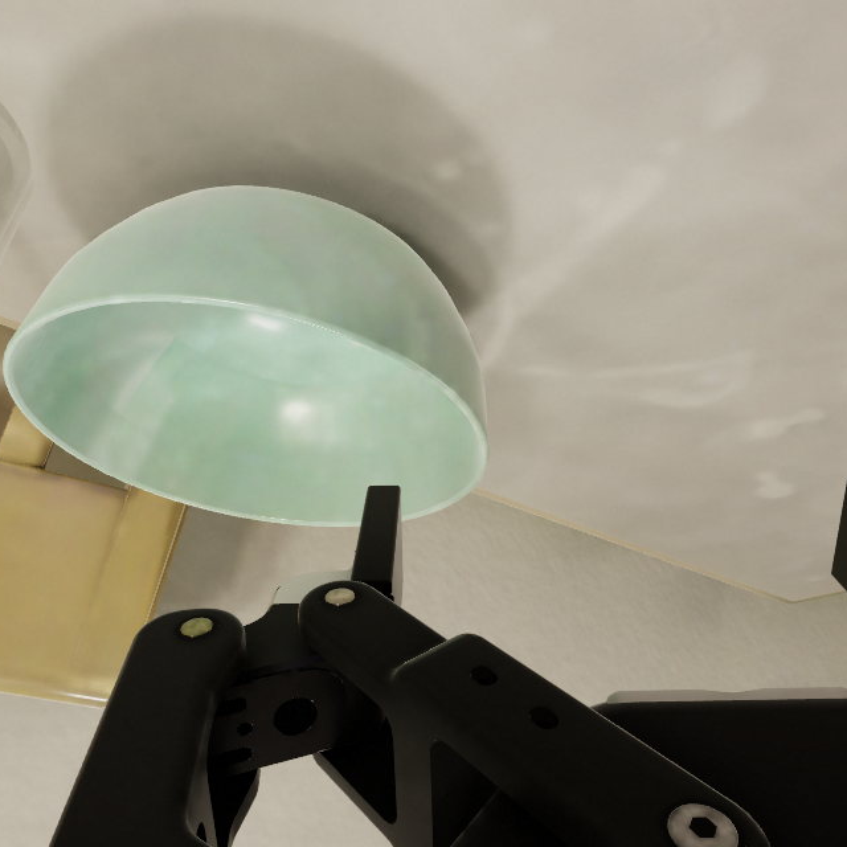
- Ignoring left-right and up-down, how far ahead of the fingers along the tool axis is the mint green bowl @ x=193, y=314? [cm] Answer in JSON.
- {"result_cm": 14.1}
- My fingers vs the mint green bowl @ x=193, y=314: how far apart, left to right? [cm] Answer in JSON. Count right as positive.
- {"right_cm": -12.9}
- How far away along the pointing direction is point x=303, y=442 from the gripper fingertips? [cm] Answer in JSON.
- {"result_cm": 14.7}
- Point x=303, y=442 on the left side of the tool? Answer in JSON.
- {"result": true}
